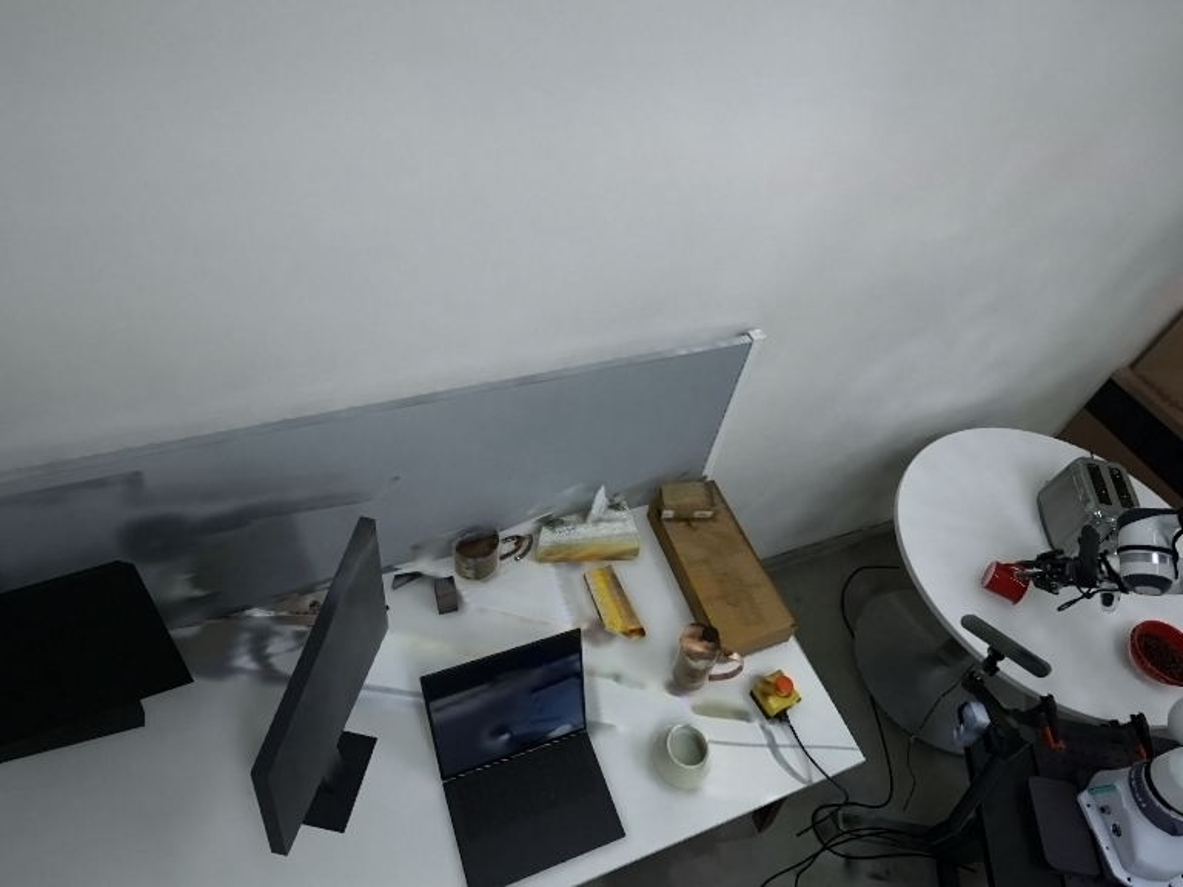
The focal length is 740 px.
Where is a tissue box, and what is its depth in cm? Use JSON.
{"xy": [613, 521], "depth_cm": 183.7}
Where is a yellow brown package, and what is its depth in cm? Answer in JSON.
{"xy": [601, 590], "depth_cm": 177.1}
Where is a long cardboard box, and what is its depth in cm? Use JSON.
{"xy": [735, 578], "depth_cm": 176.6}
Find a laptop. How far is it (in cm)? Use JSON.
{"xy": [521, 813], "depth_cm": 144.6}
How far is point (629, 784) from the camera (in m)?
1.516
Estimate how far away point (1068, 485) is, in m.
1.988
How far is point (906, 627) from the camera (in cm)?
261.4
